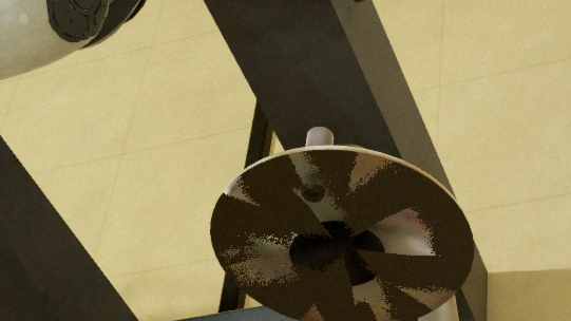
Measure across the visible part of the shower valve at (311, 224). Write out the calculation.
Real size: about 14.8 cm
Endpoints: (224, 188), (460, 287)
Size in pixels = sqrt((460 - 224)^2 + (287 - 188)^2) = 256 px
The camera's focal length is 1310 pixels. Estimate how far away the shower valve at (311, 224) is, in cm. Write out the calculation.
Distance from the camera = focal length * real size / size in pixels = 1310 * 14.8 / 256 = 75.7 cm
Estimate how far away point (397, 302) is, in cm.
77.0
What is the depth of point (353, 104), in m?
1.51
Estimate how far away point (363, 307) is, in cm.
77.6
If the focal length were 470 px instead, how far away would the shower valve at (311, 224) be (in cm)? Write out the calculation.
Distance from the camera = focal length * real size / size in pixels = 470 * 14.8 / 256 = 27.2 cm
